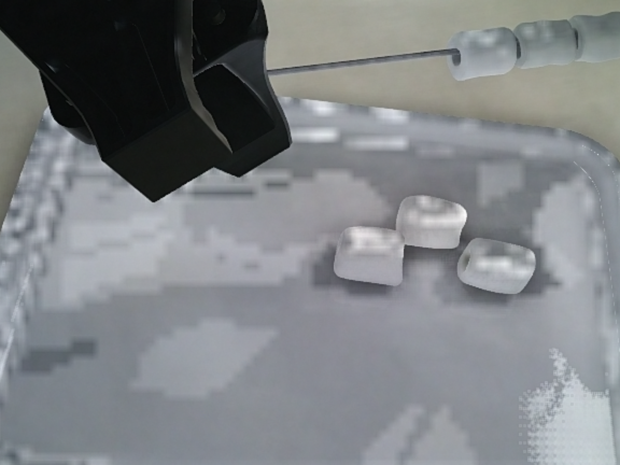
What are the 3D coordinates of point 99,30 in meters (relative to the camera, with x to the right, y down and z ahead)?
(-0.044, -0.043, 0.197)

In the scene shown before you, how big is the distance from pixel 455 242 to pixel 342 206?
0.051m

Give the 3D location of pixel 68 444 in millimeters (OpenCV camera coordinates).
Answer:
(-84, 73, 324)

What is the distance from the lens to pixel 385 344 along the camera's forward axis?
0.355m

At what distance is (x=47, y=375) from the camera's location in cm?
33.9

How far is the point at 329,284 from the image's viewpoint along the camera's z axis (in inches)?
14.50

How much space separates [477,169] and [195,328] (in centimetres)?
14.7

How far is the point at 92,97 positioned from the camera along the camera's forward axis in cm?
19.2

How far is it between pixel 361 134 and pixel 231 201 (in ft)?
0.230

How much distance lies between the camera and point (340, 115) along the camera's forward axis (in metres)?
0.418

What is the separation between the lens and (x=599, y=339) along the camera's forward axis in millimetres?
365

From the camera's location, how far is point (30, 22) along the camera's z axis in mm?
210

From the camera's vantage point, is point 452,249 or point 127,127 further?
point 452,249

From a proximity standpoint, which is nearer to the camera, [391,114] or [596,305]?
[596,305]

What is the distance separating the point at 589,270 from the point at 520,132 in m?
0.073

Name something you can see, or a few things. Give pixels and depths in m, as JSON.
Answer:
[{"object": "metal skewer", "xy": [361, 62], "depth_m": 0.364}, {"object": "white hollow cylinder", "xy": [613, 31], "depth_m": 0.379}]

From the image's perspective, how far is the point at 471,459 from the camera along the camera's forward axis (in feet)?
1.089

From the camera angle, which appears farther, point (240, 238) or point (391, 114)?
point (391, 114)
